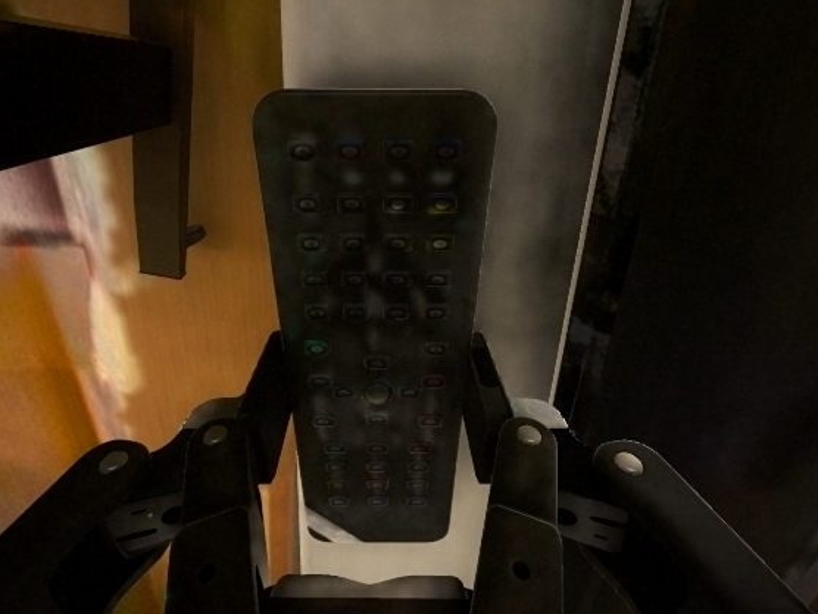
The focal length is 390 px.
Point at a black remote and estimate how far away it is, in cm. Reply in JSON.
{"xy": [399, 205], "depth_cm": 9.2}
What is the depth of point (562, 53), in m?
0.103
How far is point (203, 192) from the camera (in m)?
0.731
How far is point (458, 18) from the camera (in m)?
0.098
